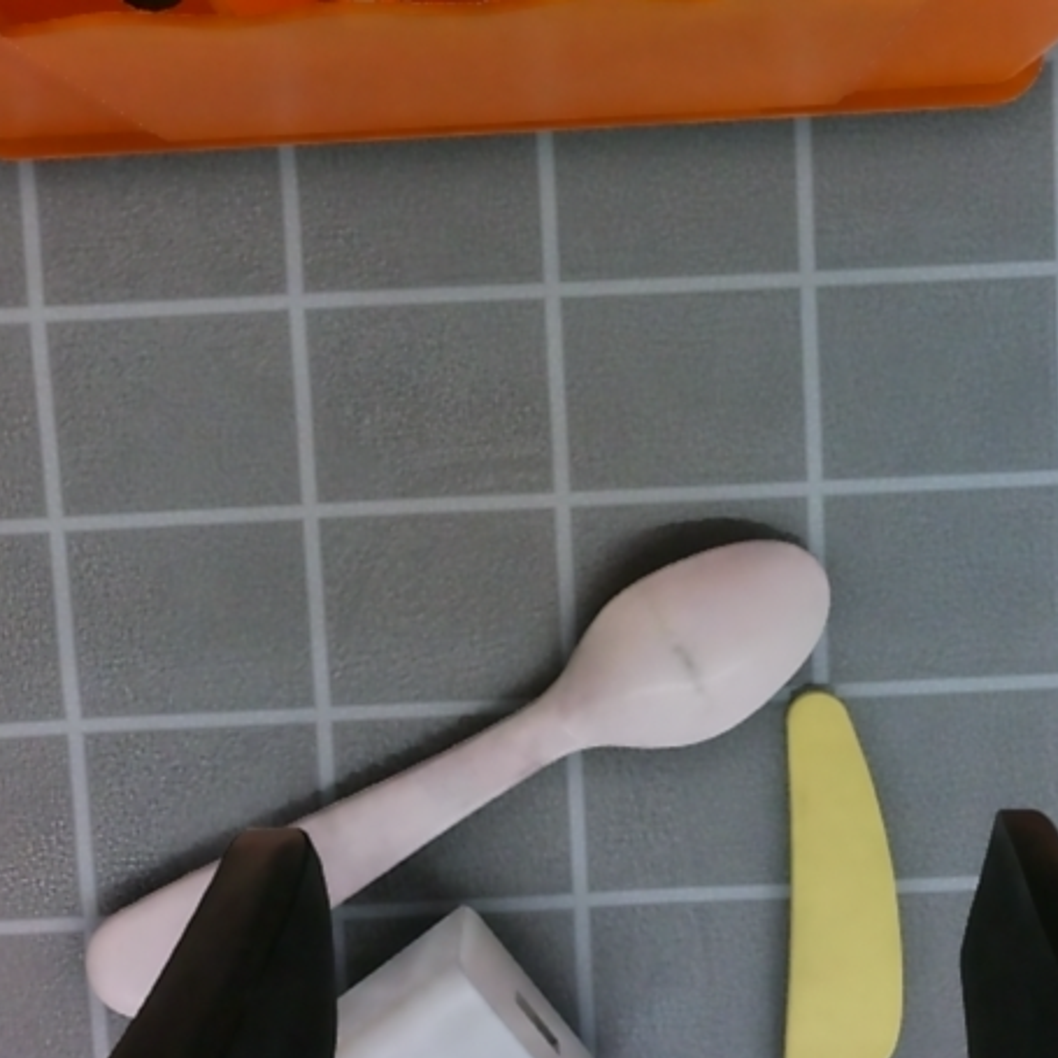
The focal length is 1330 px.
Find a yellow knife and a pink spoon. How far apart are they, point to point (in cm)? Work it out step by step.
Yellow knife: pixel (854, 889), depth ≈ 25.2 cm
Pink spoon: pixel (638, 666), depth ≈ 24.1 cm
Offset across the image ≈ 6.0 cm
Depth offset = 25.2 − 24.1 = 1.1 cm
Straight-line distance = √(offset across the image² + depth offset²) = √(6.0² + 1.1²) = 6.1 cm
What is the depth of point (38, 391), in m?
0.248
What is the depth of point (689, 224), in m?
0.247
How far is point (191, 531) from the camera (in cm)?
25.1
